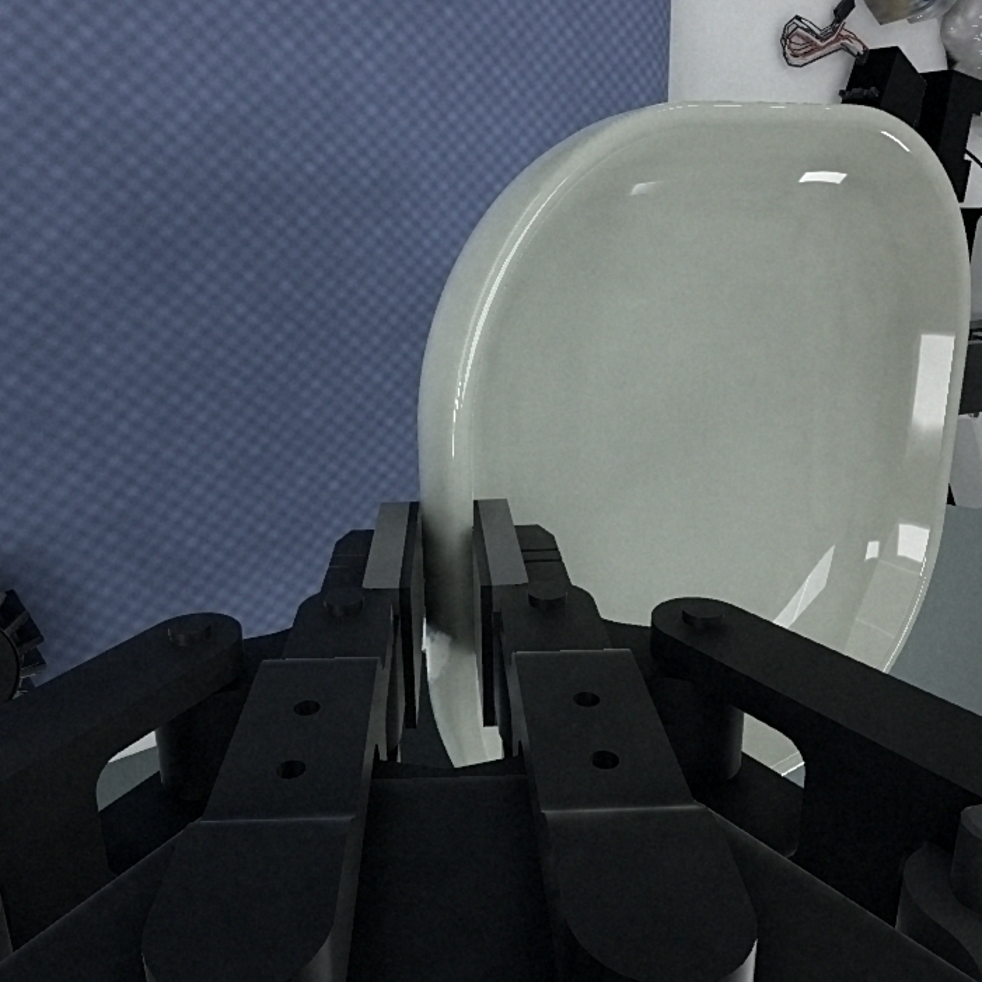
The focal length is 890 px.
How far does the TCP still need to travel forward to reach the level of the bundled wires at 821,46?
Approximately 372 mm.
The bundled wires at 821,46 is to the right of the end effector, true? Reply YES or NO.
YES.
